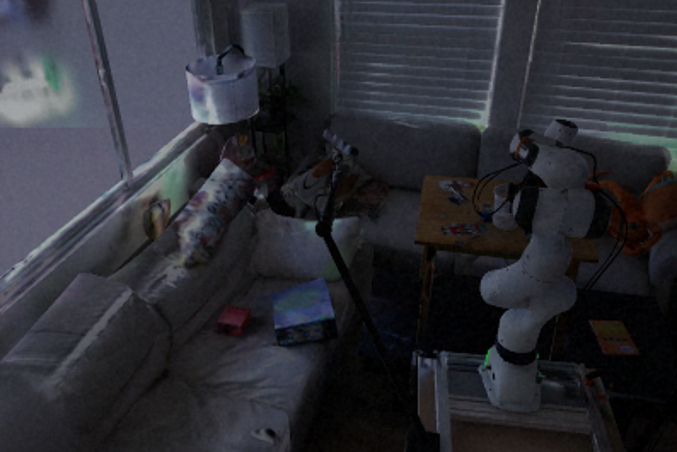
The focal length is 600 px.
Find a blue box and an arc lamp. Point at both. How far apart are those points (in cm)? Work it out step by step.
Blue box: pixel (297, 312), depth ≈ 260.8 cm
Arc lamp: pixel (219, 96), depth ≈ 292.9 cm
Offset across the image ≈ 107.7 cm
Depth offset = 292.9 − 260.8 = 32.1 cm
Distance = √(offset across the image² + depth offset²) = √(107.7² + 32.1²) = 112.4 cm
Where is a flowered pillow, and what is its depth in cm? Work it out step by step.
Position in the image: (231, 186)
Opposite edges: (189, 202), (223, 229)
Size in pixels = √((223 − 189)² + (229 − 202)²) = 43 px
True size ≈ 21.0 cm
Depth = focal length × true size / size in pixels = 600 × 21.0 / 43 = 293.0 cm
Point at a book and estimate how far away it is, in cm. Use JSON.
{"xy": [607, 336], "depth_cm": 242.9}
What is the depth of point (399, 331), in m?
2.545
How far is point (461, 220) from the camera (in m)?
2.262
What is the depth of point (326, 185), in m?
3.276
